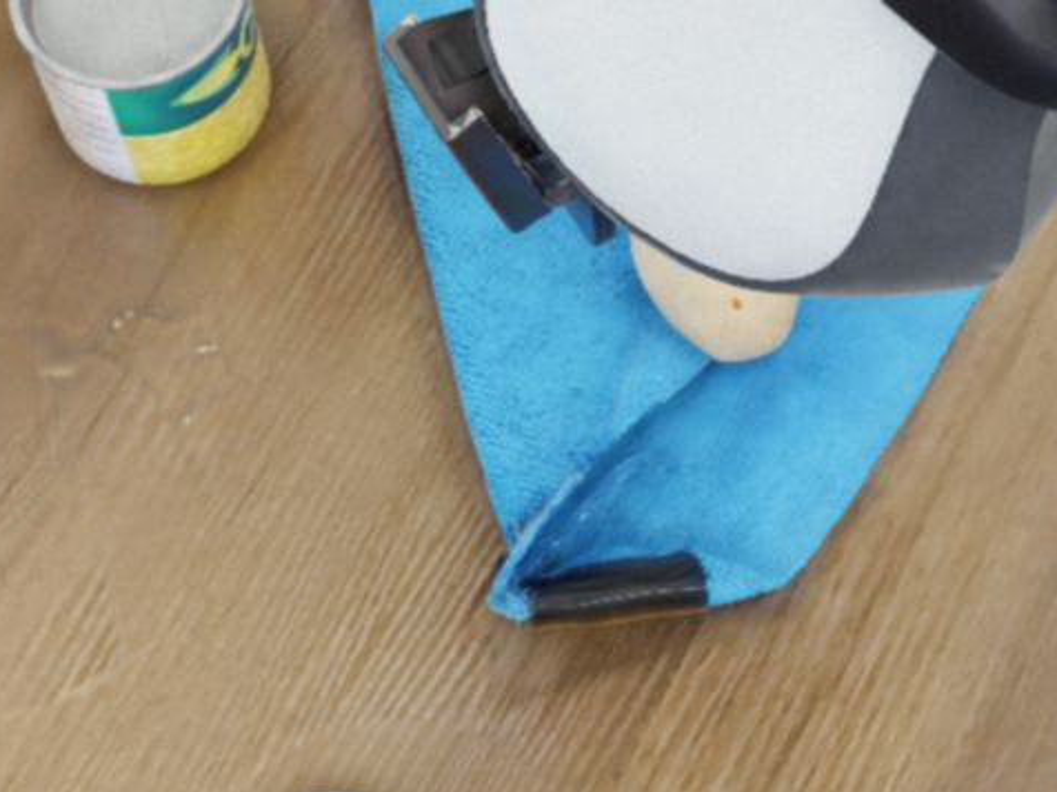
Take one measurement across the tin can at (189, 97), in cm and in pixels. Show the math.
Physical size: about 6.2 cm
Opposite edges: (62, 132), (270, 75)
Size in the image = sqrt((270 - 62)^2 + (132 - 75)^2) = 216 px
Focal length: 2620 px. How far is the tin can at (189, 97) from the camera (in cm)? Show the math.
Distance from the camera = focal length * physical size / size in the image = 2620 * 6.2 / 216 = 75.2 cm
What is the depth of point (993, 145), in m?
0.33
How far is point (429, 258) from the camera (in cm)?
73.9
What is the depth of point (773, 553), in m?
0.71
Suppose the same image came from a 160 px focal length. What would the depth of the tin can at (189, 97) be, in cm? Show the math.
Distance from the camera = focal length * physical size / size in the image = 160 * 6.2 / 216 = 4.6 cm
